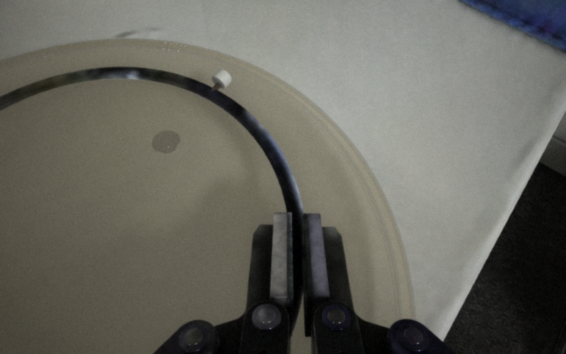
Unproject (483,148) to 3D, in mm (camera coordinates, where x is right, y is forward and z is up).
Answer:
(107, 207, 15)

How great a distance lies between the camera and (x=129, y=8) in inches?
9.83

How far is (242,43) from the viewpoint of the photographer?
23.8cm

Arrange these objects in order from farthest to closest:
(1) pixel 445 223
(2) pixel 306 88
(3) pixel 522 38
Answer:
(3) pixel 522 38 → (2) pixel 306 88 → (1) pixel 445 223

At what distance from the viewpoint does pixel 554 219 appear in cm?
116.8

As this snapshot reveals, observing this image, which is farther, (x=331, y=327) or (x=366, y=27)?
(x=366, y=27)

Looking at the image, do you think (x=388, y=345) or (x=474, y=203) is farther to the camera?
(x=474, y=203)

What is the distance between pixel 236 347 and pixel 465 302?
3.643 ft

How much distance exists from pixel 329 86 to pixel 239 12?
0.266 feet

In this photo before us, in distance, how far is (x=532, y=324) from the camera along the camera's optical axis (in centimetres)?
102.7

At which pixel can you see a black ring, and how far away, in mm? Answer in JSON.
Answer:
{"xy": [119, 73], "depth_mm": 188}

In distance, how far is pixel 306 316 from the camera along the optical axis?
0.391ft

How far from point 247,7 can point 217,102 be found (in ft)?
0.344

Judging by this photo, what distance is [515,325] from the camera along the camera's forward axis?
1.024 metres

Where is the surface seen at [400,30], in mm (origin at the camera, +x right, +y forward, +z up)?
(75, 247, 93)

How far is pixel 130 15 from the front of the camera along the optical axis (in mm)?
247

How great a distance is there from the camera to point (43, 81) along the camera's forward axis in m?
0.186

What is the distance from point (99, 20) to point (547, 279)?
4.120 ft
